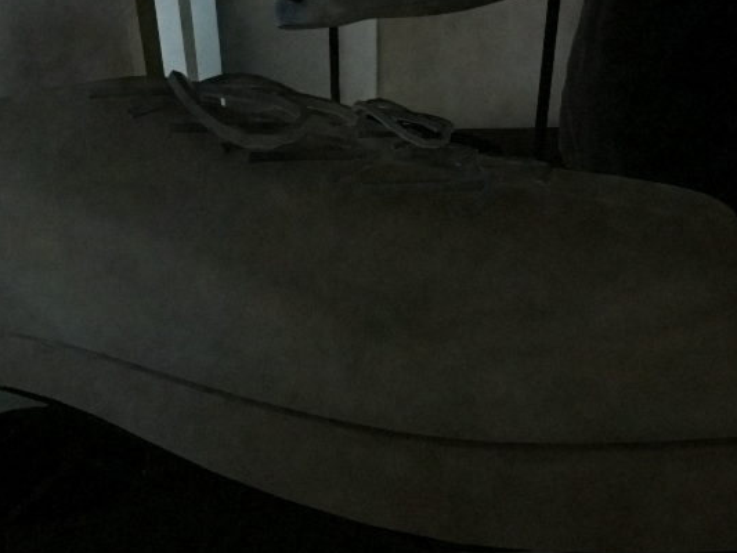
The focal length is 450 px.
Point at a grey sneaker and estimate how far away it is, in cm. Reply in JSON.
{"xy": [311, 339], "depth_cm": 8.2}
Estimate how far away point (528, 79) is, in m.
1.106
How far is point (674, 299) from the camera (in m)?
0.071
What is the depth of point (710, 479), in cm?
6.9
